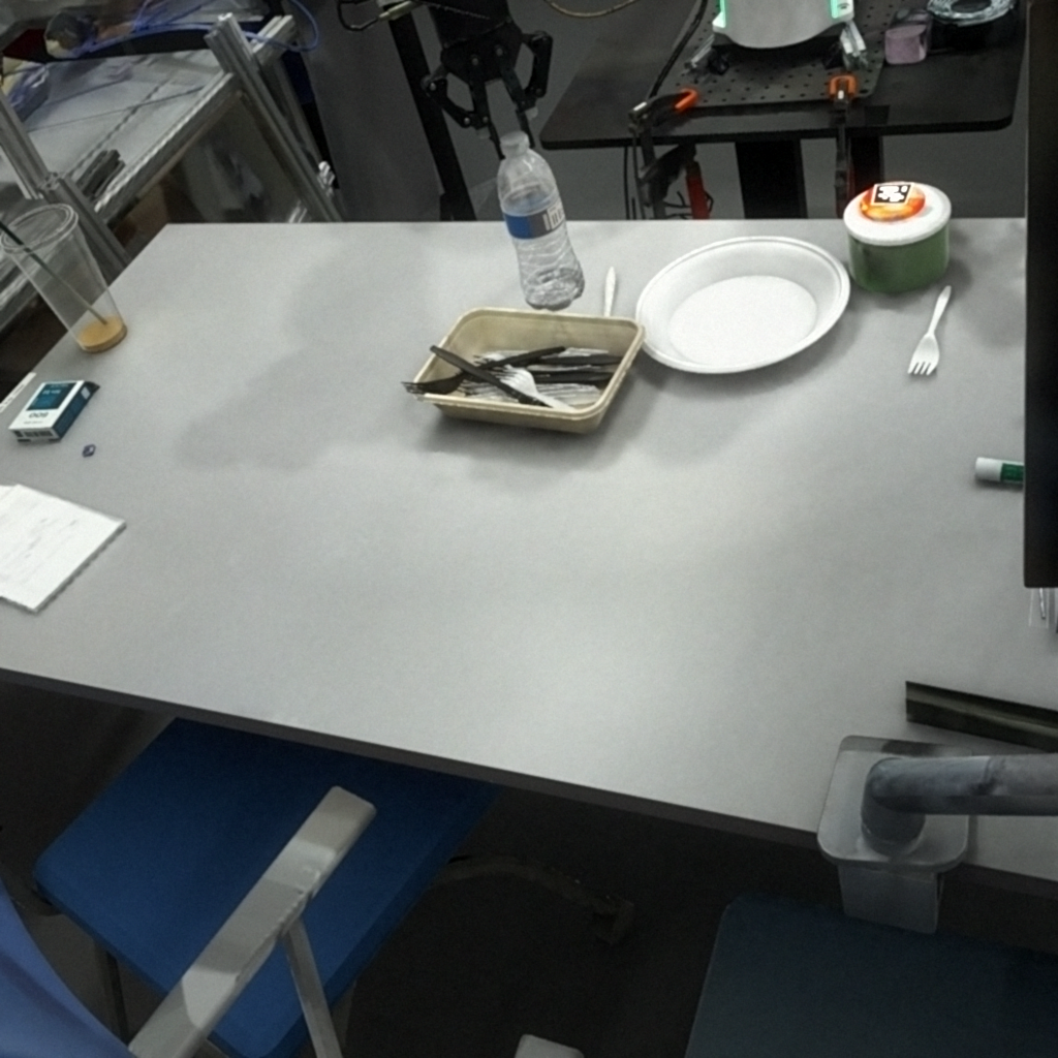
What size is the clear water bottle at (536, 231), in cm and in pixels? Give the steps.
Real size ≈ 17.8 cm
Endpoints: (513, 156), (561, 309)
Size in the image = √((561 − 513)² + (309 − 156)²) = 160 px
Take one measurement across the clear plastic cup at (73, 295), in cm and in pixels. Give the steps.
Real size ≈ 7.3 cm
Endpoints: (51, 307), (104, 280)
Size in the image = √((104 − 51)² + (307 − 280)²) = 59 px
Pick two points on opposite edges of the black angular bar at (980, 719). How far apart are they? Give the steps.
Real size ≈ 3.0 cm
Endpoints: (977, 736), (985, 696)
Size in the image = √((985 − 977)² + (736 − 696)²) = 41 px
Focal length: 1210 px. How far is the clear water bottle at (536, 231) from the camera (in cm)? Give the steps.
Depth = focal length × real size ÷ size in the image = 1210 × 17.8 ÷ 160 = 134.6 cm
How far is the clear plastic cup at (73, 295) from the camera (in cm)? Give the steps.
Depth = focal length × real size ÷ size in the image = 1210 × 7.3 ÷ 59 = 149.7 cm
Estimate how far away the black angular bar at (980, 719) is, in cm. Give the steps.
Depth = focal length × real size ÷ size in the image = 1210 × 3.0 ÷ 41 = 88.5 cm
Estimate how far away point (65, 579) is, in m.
1.25
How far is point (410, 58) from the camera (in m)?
2.54
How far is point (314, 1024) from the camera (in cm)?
108.8
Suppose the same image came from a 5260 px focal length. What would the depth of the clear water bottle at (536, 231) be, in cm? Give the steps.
Depth = focal length × real size ÷ size in the image = 5260 × 17.8 ÷ 160 = 585.2 cm
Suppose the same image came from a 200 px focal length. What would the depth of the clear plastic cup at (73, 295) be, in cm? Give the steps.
Depth = focal length × real size ÷ size in the image = 200 × 7.3 ÷ 59 = 24.7 cm
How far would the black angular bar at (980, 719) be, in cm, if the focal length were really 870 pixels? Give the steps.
Depth = focal length × real size ÷ size in the image = 870 × 3.0 ÷ 41 = 63.7 cm
